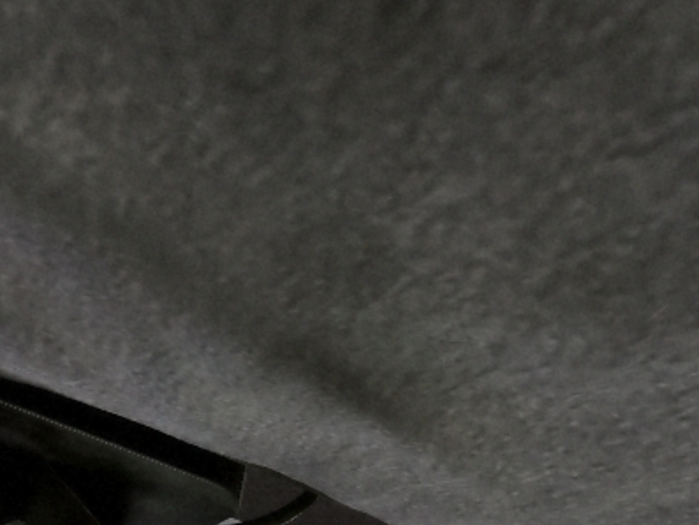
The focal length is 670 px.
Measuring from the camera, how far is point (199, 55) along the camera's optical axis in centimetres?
10.4

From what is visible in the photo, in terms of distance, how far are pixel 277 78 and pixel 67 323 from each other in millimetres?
86

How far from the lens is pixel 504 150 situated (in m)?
0.117

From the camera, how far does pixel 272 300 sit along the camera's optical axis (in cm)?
14.3

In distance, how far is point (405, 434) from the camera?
6.96 inches

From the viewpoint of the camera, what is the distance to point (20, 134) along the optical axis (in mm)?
119

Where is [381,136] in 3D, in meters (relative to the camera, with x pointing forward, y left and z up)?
(0.116, -0.005, 0.020)

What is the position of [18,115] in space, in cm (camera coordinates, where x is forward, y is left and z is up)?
(11.7, 5.9, 2.5)

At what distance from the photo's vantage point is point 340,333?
0.154 m

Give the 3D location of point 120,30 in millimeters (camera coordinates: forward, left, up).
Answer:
(105, 36, 35)

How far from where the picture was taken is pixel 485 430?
0.580 ft

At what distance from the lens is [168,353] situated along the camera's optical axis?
159 millimetres

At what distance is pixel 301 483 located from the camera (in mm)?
216
